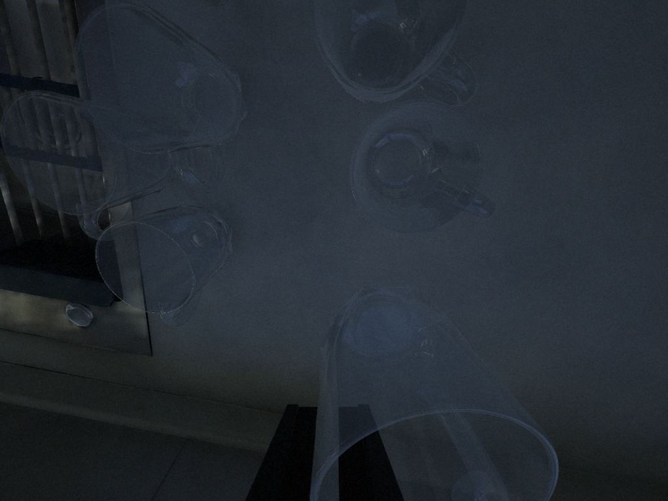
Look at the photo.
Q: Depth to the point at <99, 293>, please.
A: approximately 317 millimeters
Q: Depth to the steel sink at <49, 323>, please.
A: approximately 344 millimeters
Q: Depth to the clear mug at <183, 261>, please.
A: approximately 271 millimeters
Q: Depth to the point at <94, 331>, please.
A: approximately 342 millimeters
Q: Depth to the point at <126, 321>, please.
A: approximately 331 millimeters
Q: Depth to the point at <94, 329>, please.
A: approximately 340 millimeters
